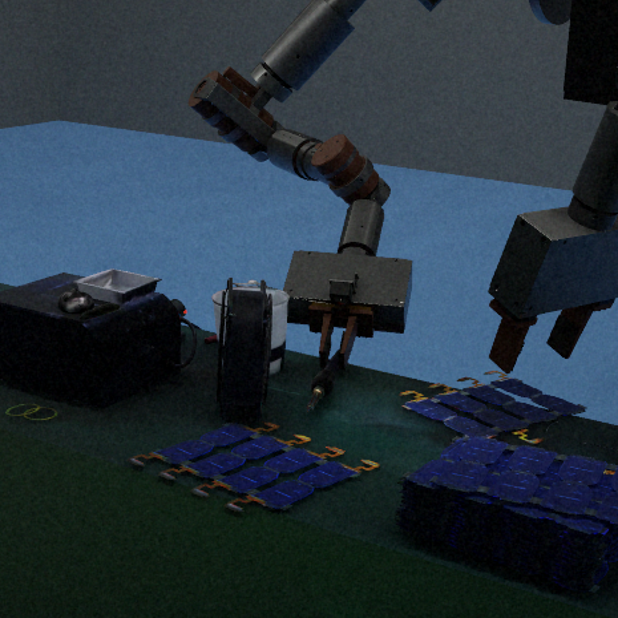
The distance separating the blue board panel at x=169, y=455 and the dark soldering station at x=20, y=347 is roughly 24.9 centimetres.
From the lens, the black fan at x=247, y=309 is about 121.4 centimetres away.
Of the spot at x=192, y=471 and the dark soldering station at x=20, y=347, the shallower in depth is the spot at x=192, y=471.
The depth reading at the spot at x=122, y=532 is 99.3 centimetres.
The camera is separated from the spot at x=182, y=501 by 105.1 centimetres.
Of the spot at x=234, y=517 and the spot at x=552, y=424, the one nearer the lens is the spot at x=234, y=517.
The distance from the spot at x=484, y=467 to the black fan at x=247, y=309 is 31.8 centimetres.
